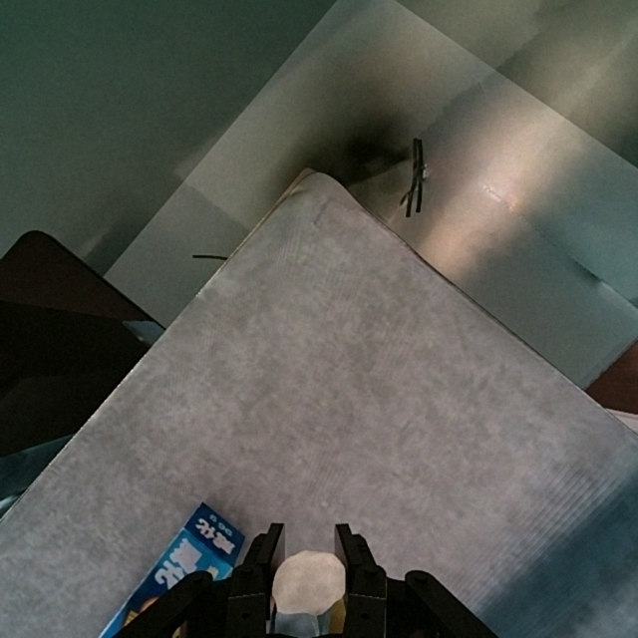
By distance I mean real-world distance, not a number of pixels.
Work out how far the spot at pixel column 269, row 547 is from the spot at pixel column 624, row 388. No need to be exact. Reply in plain English.
Answer: Close to 42 inches.
What is the distance between the spot at pixel column 39, row 433 and the spot at pixel column 2, row 346, measured point to point? No need to be exact. Reply in plain English.
Answer: 7 inches
How much distance separates the camera from the spot at pixel column 269, row 547? No need to be exact. Reply in plain English.
Answer: Roughly 6 inches from the viewpoint.
Which has the larger depth value, the spot at pixel column 2, row 346 or the spot at pixel column 347, row 614? Reply in plain English.
Answer: The spot at pixel column 2, row 346 is farther.
Checking: how far is the spot at pixel column 39, row 433 from my camera right now? No need to be exact. Reply in plain English.
Answer: Looks like 19 inches.
Determine whether the spot at pixel column 278, row 636 is located at a distance greater than 2 inches from the camera. True or false?
Answer: True
For this image, is the camera closer to the spot at pixel column 123, row 363 or not, when compared with the spot at pixel column 624, row 388? True or false?
Answer: True
